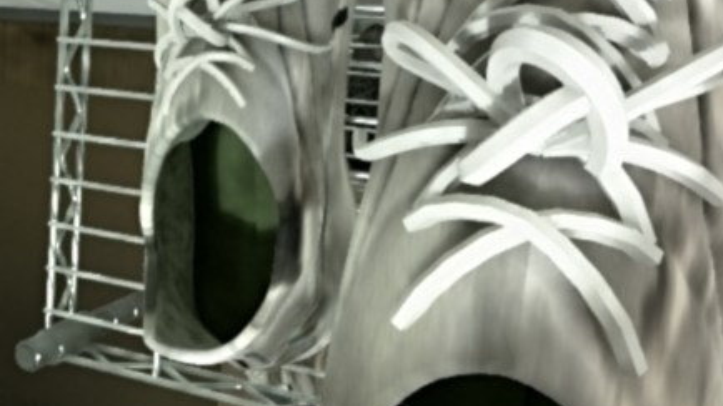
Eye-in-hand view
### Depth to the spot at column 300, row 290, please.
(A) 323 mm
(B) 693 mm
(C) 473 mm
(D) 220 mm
D

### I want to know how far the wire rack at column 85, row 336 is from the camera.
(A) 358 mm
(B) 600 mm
A

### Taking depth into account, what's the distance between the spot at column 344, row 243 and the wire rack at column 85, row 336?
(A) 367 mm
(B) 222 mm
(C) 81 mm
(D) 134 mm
B

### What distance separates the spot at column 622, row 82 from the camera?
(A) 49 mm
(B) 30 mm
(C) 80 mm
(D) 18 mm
C

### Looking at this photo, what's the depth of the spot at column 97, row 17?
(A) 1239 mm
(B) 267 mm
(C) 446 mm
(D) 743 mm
A

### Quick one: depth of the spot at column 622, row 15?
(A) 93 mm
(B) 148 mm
A

